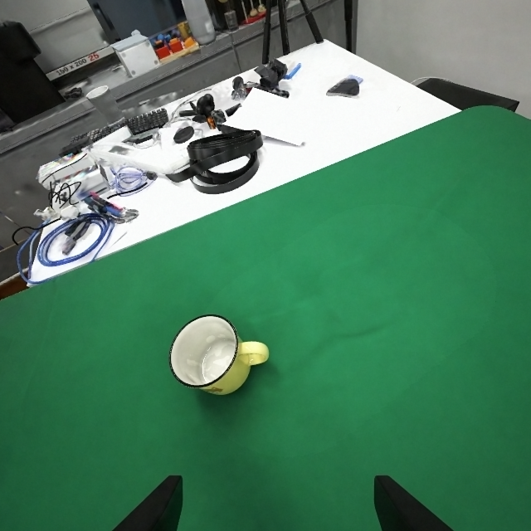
Right now, point [416, 316] is 381 mm from the gripper tips.
Looking down the gripper's axis, the fingertips are behind the yellow mug near [210, 348] by 342 mm.
Measured at the fingertips, my distance to point [491, 420] is 360 mm.
The Euclidean distance from the gripper fingertips to point [420, 377] is 340 mm.
Aligning the TCP with the yellow mug near [210, 348] requires a shift to the left.
